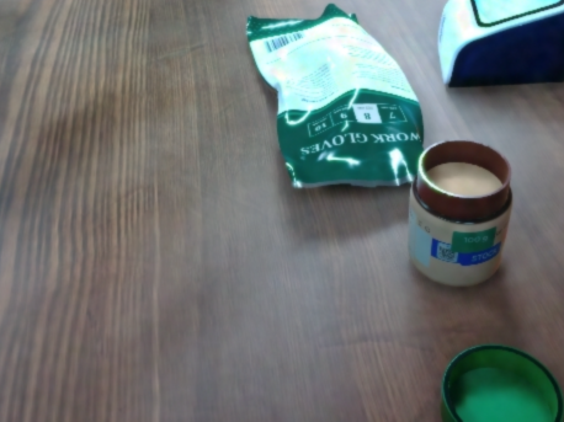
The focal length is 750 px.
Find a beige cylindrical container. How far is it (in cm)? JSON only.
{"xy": [468, 174], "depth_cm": 50.8}
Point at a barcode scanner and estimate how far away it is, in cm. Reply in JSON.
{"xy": [498, 14], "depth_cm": 71.3}
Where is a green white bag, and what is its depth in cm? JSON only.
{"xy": [366, 105], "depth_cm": 62.3}
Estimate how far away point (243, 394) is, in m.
0.454
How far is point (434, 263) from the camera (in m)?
0.501
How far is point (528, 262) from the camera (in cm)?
52.8
